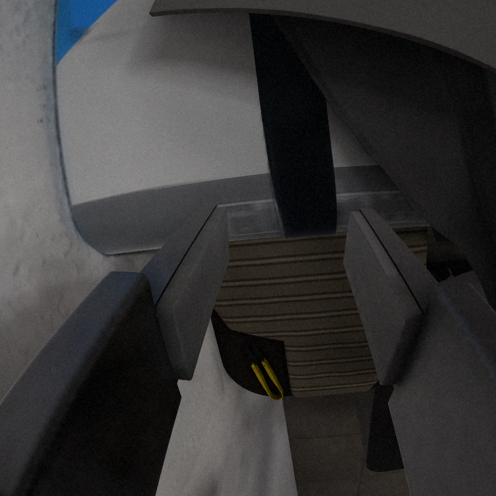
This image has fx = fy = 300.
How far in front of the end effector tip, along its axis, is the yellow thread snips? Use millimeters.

186

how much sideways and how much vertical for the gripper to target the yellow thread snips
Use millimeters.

left by 17, down by 282

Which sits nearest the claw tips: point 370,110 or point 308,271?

point 370,110

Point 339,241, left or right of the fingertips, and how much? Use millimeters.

right by 57

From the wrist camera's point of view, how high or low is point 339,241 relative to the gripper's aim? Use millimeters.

down by 99

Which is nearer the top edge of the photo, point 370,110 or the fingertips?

point 370,110

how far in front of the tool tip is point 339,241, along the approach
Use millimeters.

210

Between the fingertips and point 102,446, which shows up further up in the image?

the fingertips

